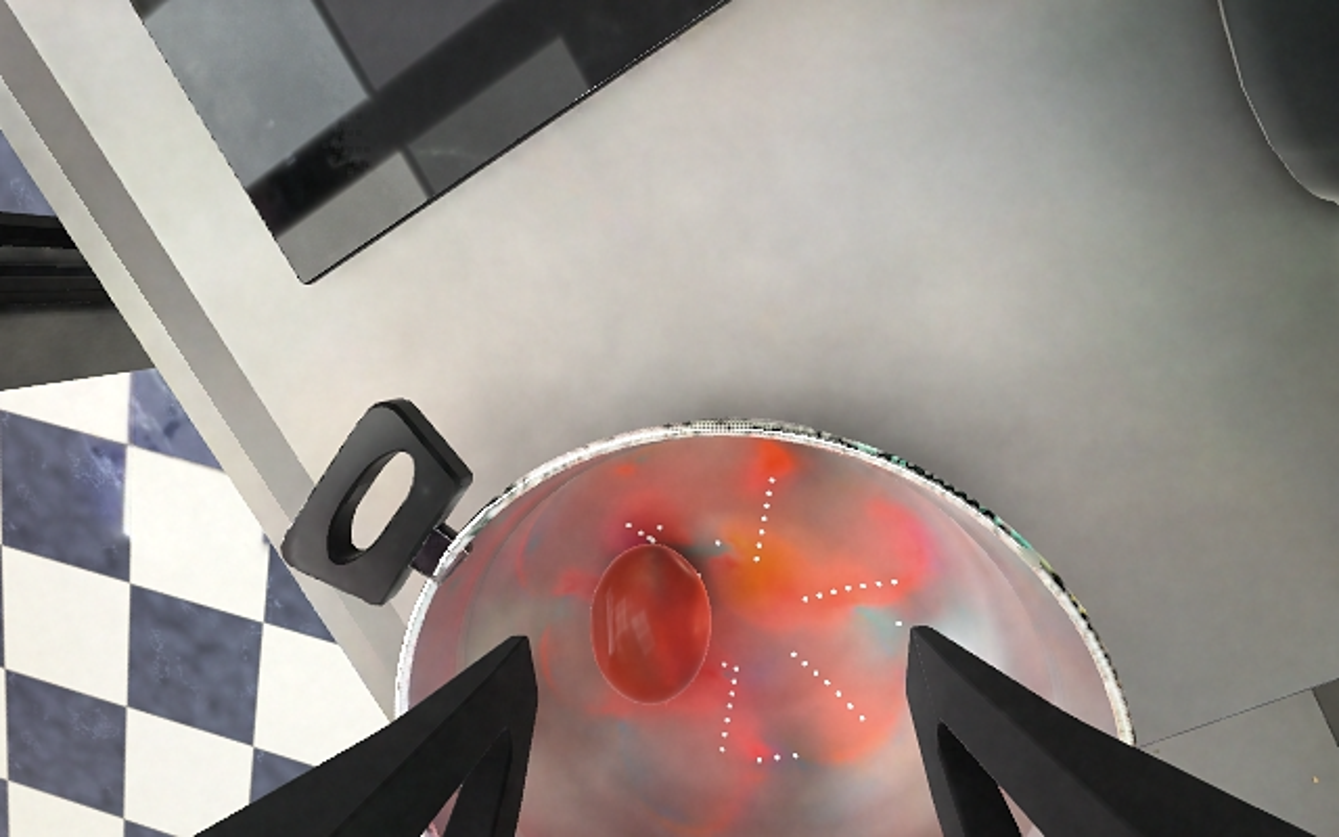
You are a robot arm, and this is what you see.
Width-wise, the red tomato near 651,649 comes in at 5 centimetres.
